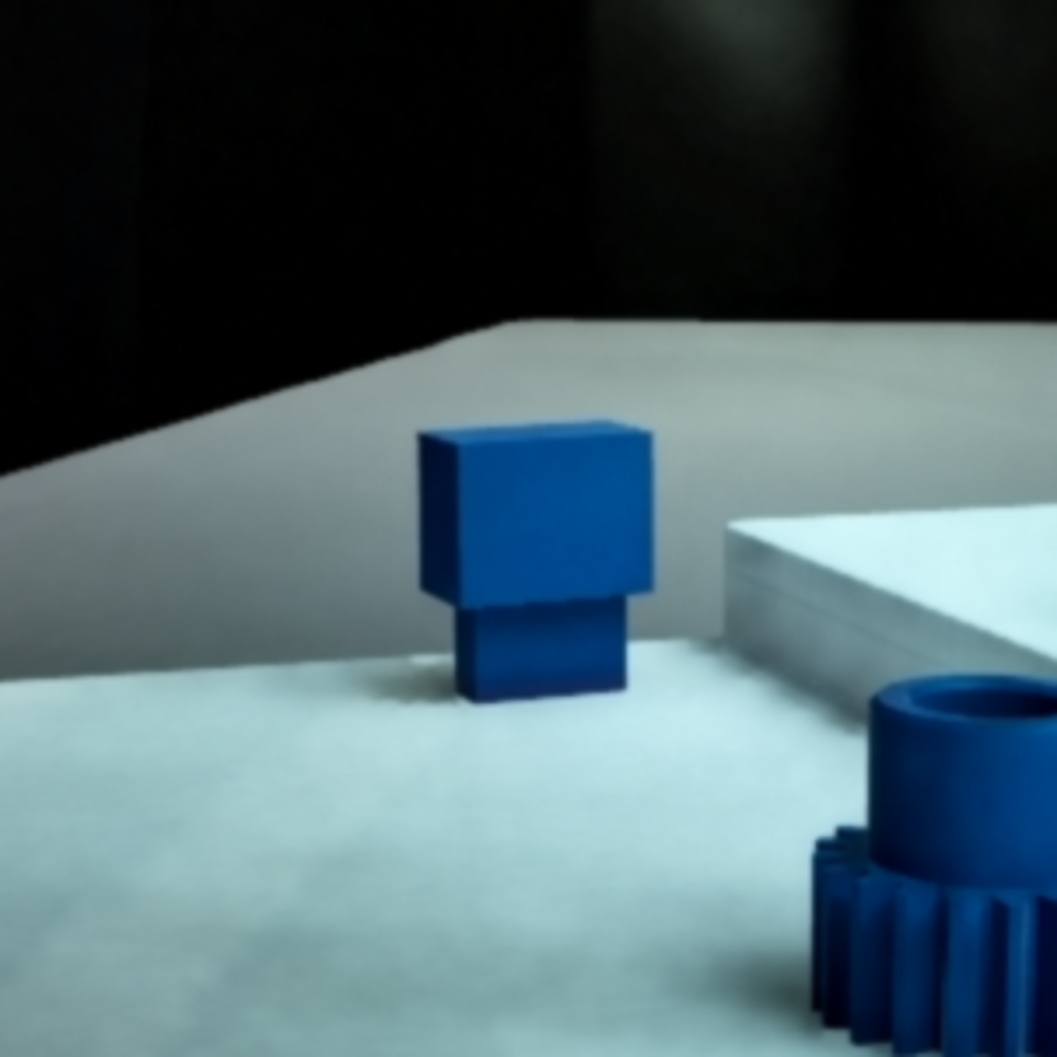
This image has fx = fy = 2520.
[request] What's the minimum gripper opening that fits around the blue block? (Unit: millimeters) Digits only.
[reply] 24
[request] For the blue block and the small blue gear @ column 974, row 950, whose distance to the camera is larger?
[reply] blue block
